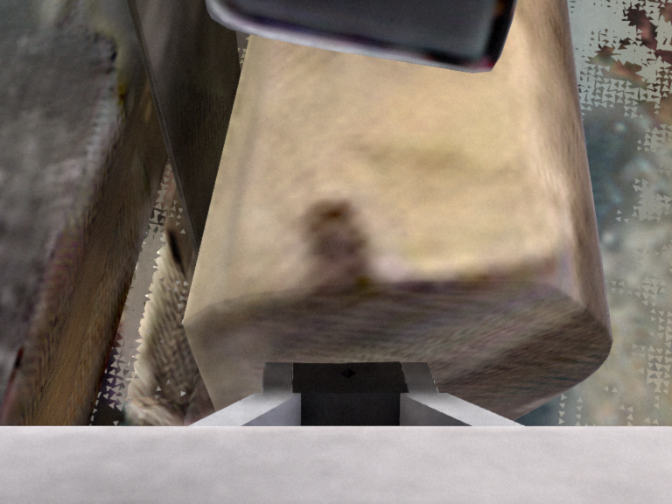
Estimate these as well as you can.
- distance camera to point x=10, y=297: 9 in.
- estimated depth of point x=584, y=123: 12 in.
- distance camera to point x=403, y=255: 7 in.
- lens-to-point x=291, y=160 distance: 7 in.
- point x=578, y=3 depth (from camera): 13 in.
